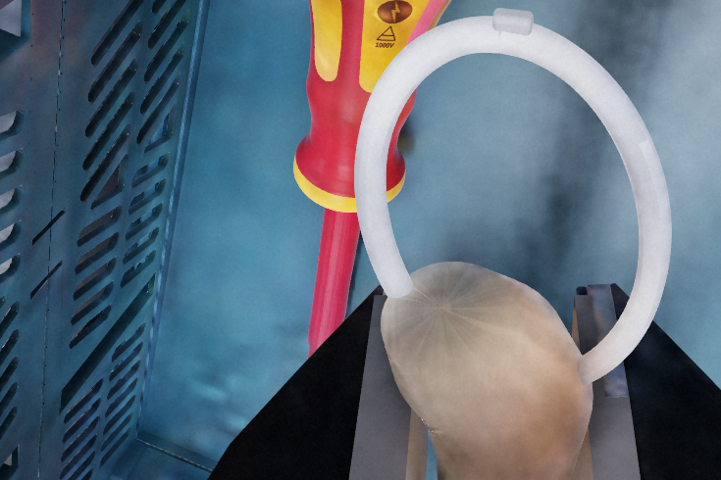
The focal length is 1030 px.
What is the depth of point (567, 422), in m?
0.11
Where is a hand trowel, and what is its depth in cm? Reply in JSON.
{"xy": [503, 375], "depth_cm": 10.0}
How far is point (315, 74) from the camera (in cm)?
21.2
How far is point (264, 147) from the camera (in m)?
0.26
